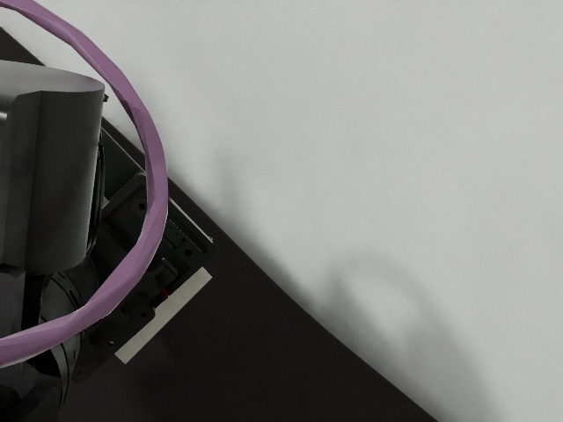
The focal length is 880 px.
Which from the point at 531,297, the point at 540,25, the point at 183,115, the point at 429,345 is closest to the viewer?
the point at 540,25

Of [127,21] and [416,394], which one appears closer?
[416,394]

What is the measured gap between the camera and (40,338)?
0.741 feet

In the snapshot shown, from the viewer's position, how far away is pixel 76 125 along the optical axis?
26.8 cm

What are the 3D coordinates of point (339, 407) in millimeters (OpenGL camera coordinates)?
(37, -126, -565)

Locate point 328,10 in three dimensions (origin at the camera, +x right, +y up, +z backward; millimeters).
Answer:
(27, 114, -503)

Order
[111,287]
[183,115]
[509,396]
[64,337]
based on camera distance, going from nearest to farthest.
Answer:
[64,337], [111,287], [509,396], [183,115]

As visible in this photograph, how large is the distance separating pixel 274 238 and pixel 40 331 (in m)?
0.427

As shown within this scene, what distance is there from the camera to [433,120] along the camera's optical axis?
0.475 meters

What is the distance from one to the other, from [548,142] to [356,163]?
0.143 m

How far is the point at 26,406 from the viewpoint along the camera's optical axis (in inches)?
9.49

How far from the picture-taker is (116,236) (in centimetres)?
38.6

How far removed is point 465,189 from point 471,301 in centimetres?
7.3

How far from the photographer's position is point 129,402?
556mm

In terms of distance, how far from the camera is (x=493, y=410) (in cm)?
53.8

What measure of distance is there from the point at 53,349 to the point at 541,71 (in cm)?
25.5

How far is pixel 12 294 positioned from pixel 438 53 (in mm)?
277

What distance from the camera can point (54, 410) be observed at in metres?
0.258

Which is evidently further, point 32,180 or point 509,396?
point 509,396

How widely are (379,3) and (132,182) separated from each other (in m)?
0.173

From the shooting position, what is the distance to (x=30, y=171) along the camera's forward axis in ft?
0.853

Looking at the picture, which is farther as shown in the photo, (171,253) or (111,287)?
(171,253)

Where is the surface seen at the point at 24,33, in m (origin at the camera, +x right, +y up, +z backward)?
(-0.246, 0.169, -0.844)
